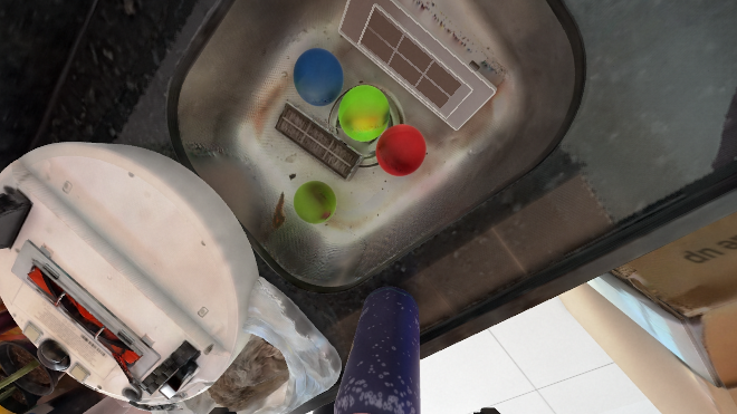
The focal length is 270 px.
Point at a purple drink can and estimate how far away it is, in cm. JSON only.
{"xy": [392, 394], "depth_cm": 19.2}
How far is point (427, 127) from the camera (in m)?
0.406
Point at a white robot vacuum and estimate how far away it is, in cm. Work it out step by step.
Location: (118, 208)
Edge pixels: (46, 145), (203, 391)
Apparent size = √((203 - 46)² + (391 - 145)²) = 292 px
True size ≈ 33.2 cm
Distance from the camera = focal length · true size / apparent size = 270 · 33.2 / 292 = 30.7 cm
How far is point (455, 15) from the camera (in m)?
0.341
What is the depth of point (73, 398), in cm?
58.6
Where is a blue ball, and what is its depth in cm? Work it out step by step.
Location: (328, 83)
Edge pixels: (293, 76), (343, 76)
Apparent size = 343 - 293 = 50 px
True size ≈ 6.6 cm
Distance from the camera = focal length · true size / apparent size = 270 · 6.6 / 50 = 35.6 cm
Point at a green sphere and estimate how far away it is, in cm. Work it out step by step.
Location: (321, 208)
Edge pixels: (315, 180), (315, 224)
Apparent size = 224 - 180 = 44 px
True size ≈ 6.7 cm
Distance from the camera = focal length · true size / apparent size = 270 · 6.7 / 44 = 41.1 cm
